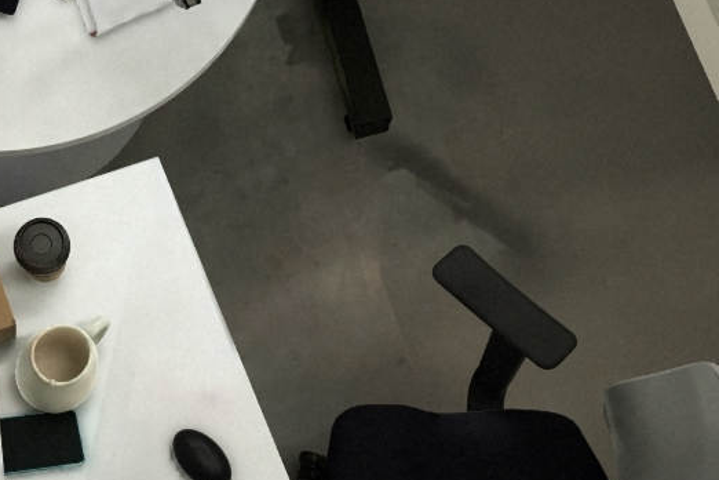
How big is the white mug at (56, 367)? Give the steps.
True size: about 13.5 cm
Edge pixels: (45, 412), (68, 324)
Size in the image = sqrt((68 - 45)^2 + (412 - 324)^2) = 91 px
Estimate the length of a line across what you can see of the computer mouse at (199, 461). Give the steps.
True size: about 6.0 cm
Edge pixels: (187, 474), (217, 444)
Size in the image = sqrt((217 - 187)^2 + (474 - 444)^2) = 42 px
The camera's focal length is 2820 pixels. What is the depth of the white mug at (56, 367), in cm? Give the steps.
Distance from the camera = focal length * true size / size in the image = 2820 * 13.5 / 91 = 418.4 cm
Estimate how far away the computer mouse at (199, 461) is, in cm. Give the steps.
Distance from the camera = focal length * true size / size in the image = 2820 * 6.0 / 42 = 402.9 cm
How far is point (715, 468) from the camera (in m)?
3.749
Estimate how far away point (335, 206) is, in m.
4.932
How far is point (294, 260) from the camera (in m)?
4.895
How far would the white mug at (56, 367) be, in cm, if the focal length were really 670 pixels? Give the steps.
Distance from the camera = focal length * true size / size in the image = 670 * 13.5 / 91 = 99.4 cm
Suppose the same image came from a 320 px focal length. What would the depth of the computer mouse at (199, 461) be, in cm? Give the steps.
Distance from the camera = focal length * true size / size in the image = 320 * 6.0 / 42 = 45.7 cm
